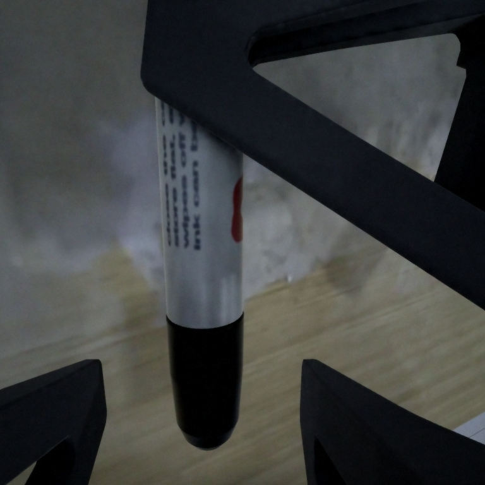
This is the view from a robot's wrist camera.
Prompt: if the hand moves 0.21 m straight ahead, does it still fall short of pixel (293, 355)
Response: No.

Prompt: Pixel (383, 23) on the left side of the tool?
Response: No.

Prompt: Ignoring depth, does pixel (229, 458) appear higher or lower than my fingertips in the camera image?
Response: Lower.

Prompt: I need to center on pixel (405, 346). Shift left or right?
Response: Right.

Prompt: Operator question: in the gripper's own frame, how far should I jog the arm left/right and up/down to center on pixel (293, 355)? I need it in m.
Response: Right 0.03 m, then down 0.06 m.

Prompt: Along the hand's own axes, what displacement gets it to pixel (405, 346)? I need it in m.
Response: Right 0.11 m, then down 0.07 m, then forward 0.14 m.

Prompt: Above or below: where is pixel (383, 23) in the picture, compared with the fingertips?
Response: Above.

